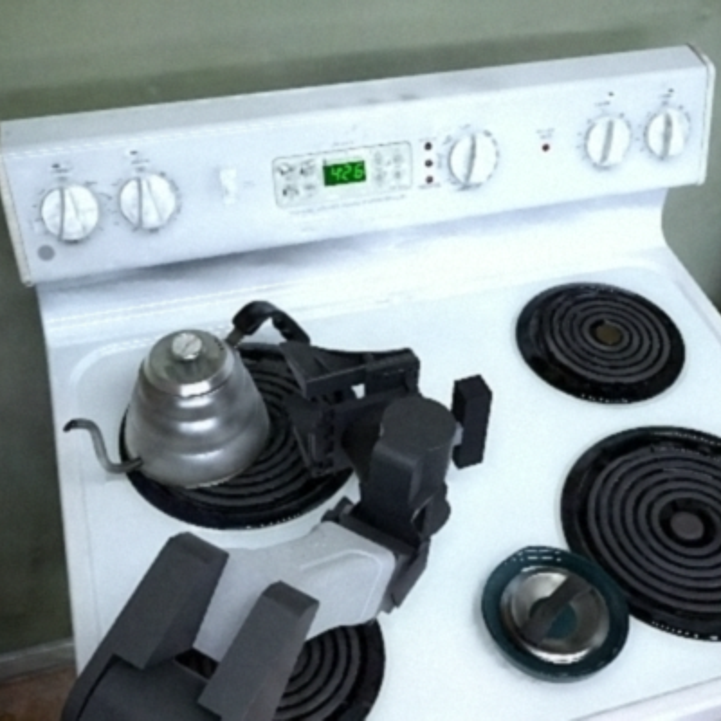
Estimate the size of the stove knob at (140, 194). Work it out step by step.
Physical size ≈ 5.2 cm
Edges: (126, 180), (165, 219)
Size in the image = √((165 - 126)² + (219 - 180)²) = 55 px
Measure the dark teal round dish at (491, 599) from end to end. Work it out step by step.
Physical size ≈ 13.1 cm
Edges: (502, 562), (607, 667)
Size in the image = √((607 - 502)² + (667 - 562)²) = 148 px
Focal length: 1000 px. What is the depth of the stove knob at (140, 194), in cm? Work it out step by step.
Distance = focal length · physical size / size in the image = 1000 · 5.2 / 55 = 94.5 cm
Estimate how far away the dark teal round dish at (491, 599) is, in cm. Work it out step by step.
Distance = focal length · physical size / size in the image = 1000 · 13.1 / 148 = 88.5 cm
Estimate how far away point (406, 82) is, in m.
1.038
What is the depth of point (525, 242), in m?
1.214
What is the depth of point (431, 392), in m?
1.066
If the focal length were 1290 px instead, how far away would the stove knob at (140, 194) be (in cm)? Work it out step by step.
Distance = focal length · physical size / size in the image = 1290 · 5.2 / 55 = 122.0 cm
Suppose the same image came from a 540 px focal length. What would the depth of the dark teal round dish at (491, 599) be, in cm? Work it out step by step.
Distance = focal length · physical size / size in the image = 540 · 13.1 / 148 = 47.8 cm
